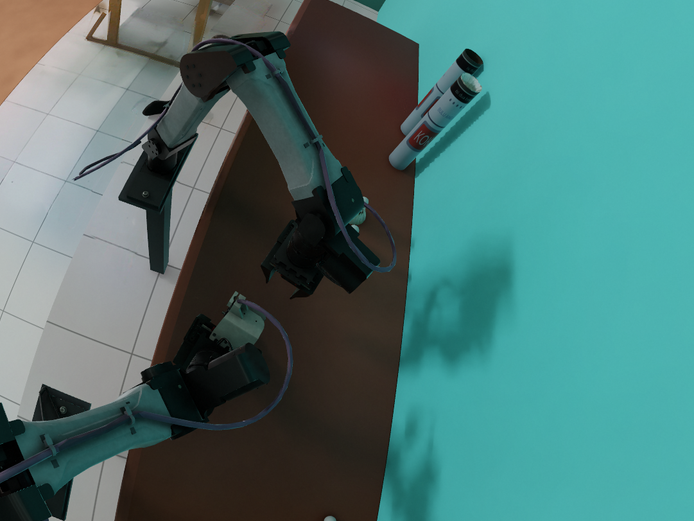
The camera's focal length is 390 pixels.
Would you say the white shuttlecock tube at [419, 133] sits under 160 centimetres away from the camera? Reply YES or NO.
YES.

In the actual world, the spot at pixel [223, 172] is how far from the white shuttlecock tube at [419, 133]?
49.4 centimetres.

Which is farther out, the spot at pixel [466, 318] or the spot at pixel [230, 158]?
The spot at pixel [230, 158].

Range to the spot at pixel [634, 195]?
41.4 centimetres.

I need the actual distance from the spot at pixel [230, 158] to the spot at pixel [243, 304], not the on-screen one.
45.9 centimetres.

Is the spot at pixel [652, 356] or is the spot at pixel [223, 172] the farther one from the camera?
The spot at pixel [223, 172].

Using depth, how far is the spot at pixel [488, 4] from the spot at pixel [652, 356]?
106.9 centimetres.

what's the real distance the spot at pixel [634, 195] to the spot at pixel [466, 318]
36.7 centimetres.

